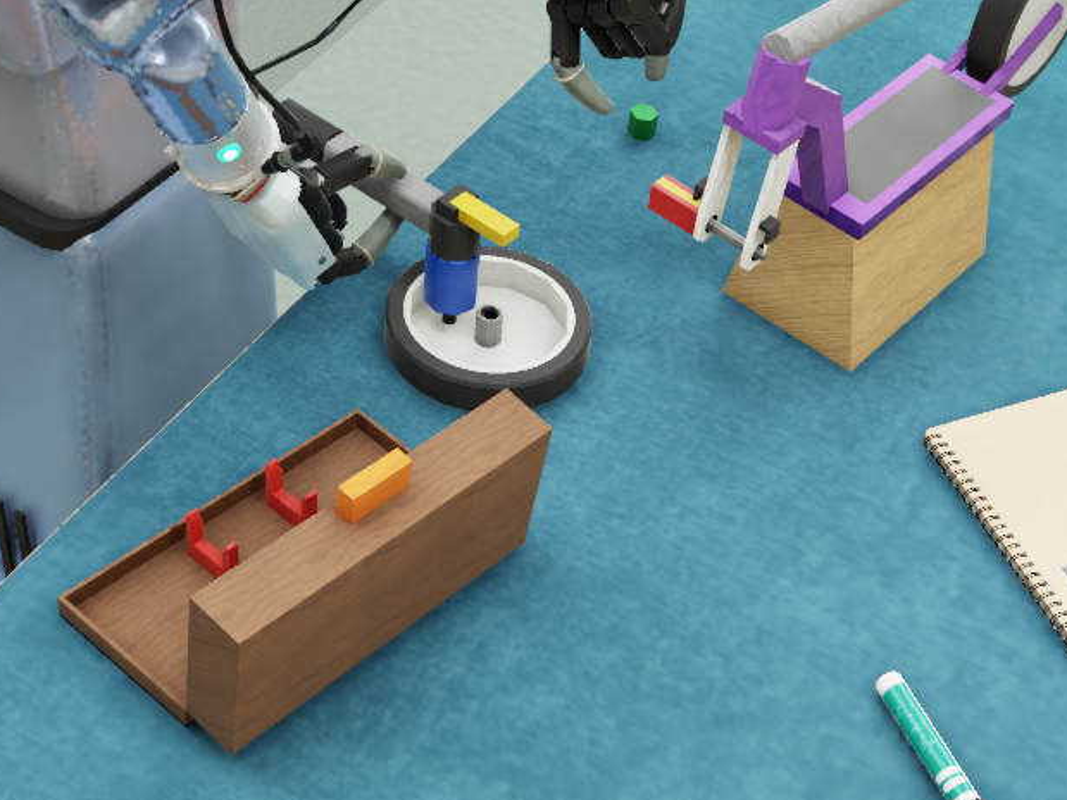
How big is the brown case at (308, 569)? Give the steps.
True size ~ 27.7 cm
Endpoints: (134, 682), (542, 419)
Apparent size = sqrt((542 - 134)**2 + (682 - 419)**2) = 485 px
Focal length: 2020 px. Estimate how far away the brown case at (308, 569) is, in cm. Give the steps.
Distance = focal length * true size / apparent size = 2020 * 27.7 / 485 = 115.4 cm
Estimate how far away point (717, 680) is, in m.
1.24
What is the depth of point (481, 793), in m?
1.16
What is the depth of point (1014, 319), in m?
1.51
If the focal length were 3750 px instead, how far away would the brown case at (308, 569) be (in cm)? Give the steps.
Distance = focal length * true size / apparent size = 3750 * 27.7 / 485 = 214.2 cm
